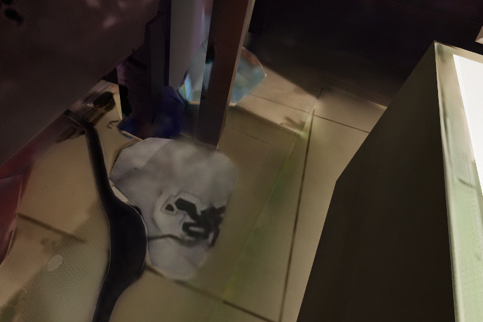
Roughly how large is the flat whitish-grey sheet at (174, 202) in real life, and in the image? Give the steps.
True span: about 16.9 cm
Edges: (112, 182), (223, 218)
Apparent span = sqrt((223 - 112)^2 + (218 - 182)^2) = 117 px
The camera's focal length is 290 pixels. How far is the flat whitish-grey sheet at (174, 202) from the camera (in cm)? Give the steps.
Depth = focal length * true span / apparent span = 290 * 16.9 / 117 = 41.9 cm
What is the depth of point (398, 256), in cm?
18.2
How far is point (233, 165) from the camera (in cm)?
47.9
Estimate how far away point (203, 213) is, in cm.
40.8
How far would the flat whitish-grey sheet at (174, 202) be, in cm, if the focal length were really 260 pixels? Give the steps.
Depth = focal length * true span / apparent span = 260 * 16.9 / 117 = 37.6 cm
